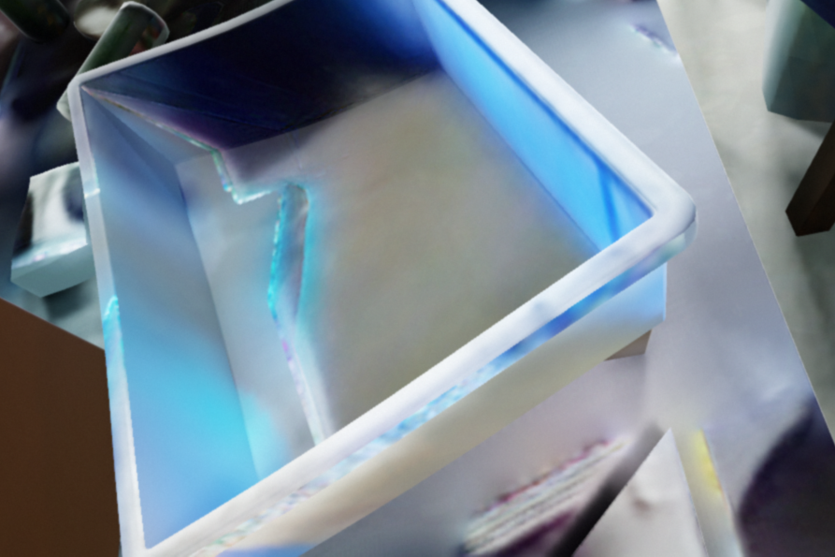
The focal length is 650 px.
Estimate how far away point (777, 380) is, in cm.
28.8
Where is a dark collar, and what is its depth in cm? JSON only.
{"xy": [52, 21], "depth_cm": 50.6}
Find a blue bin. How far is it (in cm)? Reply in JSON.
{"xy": [458, 271], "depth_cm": 29.8}
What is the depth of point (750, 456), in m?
0.277
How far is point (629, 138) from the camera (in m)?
0.360
